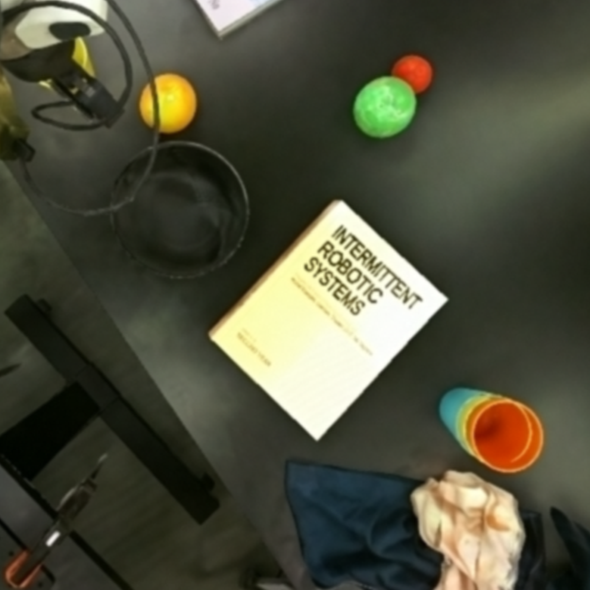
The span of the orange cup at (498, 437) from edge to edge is 8.3 centimetres.
